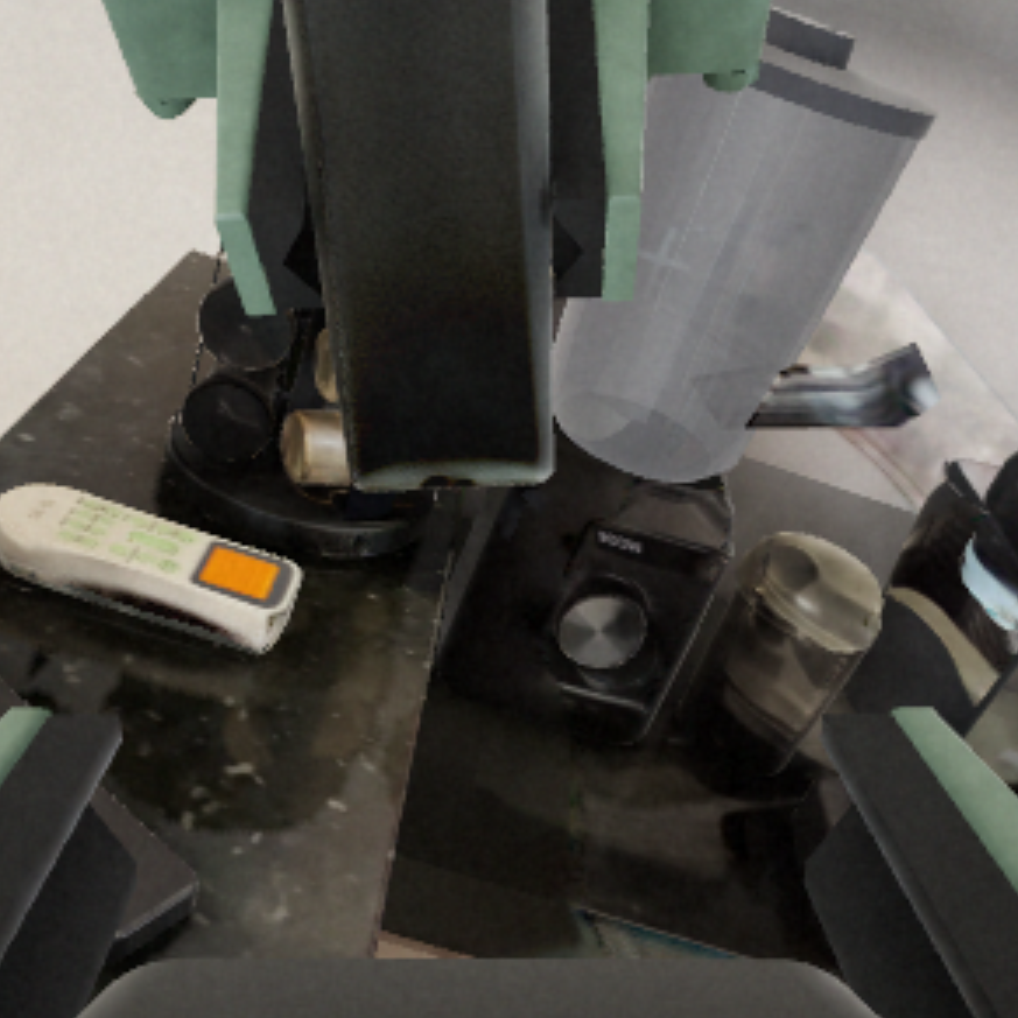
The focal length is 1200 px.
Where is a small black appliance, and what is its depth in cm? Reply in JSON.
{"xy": [634, 561], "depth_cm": 79.0}
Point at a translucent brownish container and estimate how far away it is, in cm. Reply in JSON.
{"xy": [792, 673], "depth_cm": 83.4}
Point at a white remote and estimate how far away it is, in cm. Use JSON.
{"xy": [43, 536], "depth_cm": 54.6}
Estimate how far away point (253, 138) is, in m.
0.179
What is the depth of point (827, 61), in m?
0.679
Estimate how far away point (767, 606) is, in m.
0.825
